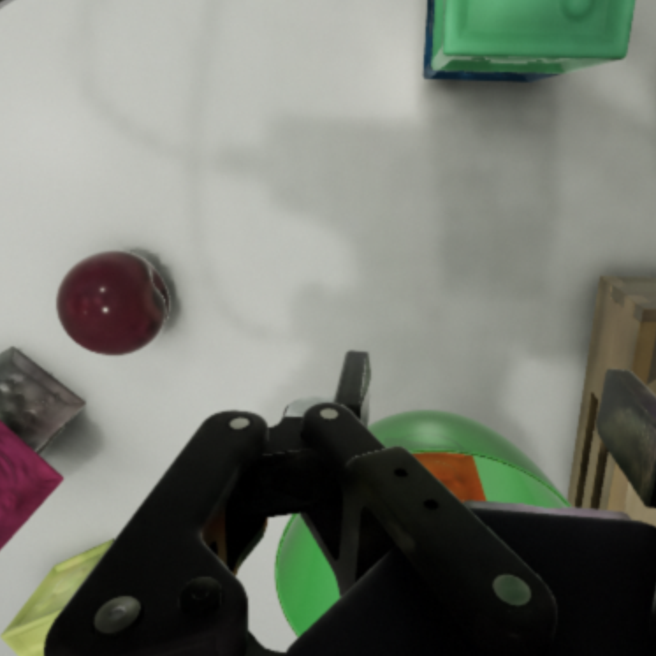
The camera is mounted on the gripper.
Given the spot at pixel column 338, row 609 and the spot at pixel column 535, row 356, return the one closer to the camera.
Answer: the spot at pixel column 338, row 609
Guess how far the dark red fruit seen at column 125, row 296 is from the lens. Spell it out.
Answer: twenty-six centimetres
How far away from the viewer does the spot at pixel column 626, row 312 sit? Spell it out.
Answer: twenty-four centimetres
